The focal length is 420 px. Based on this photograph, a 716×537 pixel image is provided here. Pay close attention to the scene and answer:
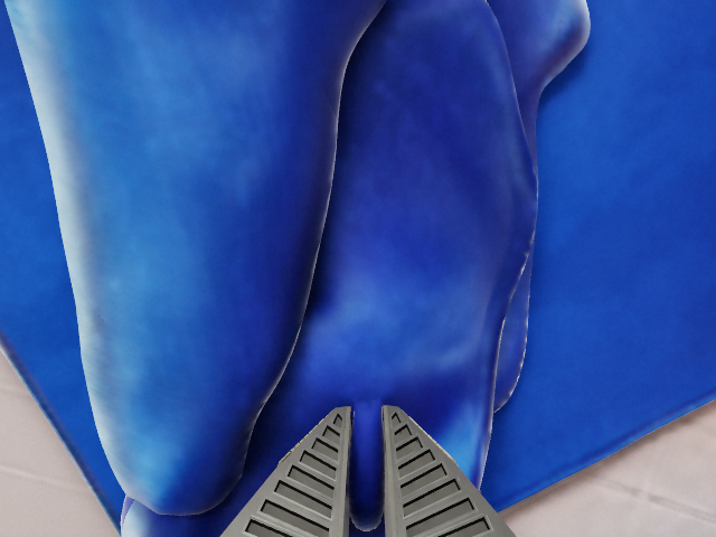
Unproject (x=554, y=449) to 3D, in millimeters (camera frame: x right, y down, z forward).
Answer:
(81, 75, 170)

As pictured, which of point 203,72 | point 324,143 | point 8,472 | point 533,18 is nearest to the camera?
point 203,72

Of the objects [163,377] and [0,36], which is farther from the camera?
[0,36]

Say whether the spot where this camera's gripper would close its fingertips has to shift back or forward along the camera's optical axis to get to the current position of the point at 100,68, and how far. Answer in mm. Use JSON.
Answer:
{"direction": "back", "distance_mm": 31}

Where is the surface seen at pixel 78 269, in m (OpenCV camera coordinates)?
(-0.068, 0.000, 0.102)

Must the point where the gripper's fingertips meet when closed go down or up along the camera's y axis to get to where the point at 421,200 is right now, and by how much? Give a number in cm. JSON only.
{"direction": "up", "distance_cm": 7.2}

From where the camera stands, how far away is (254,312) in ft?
0.349

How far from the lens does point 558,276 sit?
0.165 metres

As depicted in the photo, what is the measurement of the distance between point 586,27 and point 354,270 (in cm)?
12.4

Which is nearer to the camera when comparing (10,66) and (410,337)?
(410,337)

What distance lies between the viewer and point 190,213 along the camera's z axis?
96 mm

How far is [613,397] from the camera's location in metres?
0.168

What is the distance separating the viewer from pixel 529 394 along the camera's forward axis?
16.9 cm

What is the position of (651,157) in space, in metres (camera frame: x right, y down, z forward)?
(0.113, -0.043, 0.158)

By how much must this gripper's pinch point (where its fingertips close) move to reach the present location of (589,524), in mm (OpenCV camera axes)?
(96, 58, 54)

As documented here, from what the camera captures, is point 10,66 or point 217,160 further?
point 10,66

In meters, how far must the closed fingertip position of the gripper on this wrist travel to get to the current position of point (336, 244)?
0.059

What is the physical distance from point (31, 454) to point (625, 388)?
251mm

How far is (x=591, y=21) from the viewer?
152mm

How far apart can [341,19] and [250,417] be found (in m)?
0.109

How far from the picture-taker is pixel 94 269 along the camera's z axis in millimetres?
101

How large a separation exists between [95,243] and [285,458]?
0.226 ft

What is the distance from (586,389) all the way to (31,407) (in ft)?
0.761

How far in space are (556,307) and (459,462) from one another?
0.243 ft

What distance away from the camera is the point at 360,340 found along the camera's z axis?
0.392 ft

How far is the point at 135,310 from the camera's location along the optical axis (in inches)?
4.06

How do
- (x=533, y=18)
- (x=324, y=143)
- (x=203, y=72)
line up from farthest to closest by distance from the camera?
(x=533, y=18)
(x=324, y=143)
(x=203, y=72)
